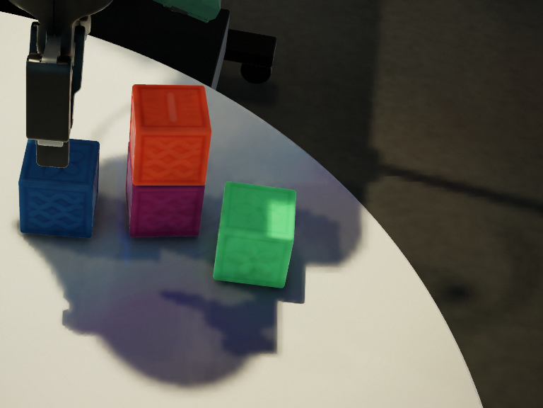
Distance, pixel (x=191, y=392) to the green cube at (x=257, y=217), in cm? 13.8
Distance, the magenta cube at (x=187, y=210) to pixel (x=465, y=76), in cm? 155.5
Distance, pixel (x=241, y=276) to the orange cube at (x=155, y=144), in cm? 11.9
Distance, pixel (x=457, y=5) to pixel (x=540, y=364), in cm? 100.4
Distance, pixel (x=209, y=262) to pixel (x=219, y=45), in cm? 114.8
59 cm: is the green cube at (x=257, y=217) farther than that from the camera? Yes
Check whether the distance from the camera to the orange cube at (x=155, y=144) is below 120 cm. Yes
